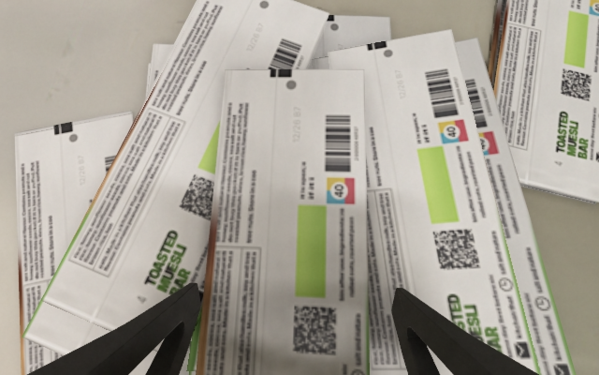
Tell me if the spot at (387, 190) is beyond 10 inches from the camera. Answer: no
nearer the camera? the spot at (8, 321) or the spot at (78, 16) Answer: the spot at (8, 321)
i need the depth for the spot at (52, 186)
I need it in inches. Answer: 6.0 inches
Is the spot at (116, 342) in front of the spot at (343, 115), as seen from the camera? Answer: yes
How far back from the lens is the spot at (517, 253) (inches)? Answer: 4.7 inches
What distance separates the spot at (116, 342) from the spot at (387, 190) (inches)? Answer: 5.1 inches
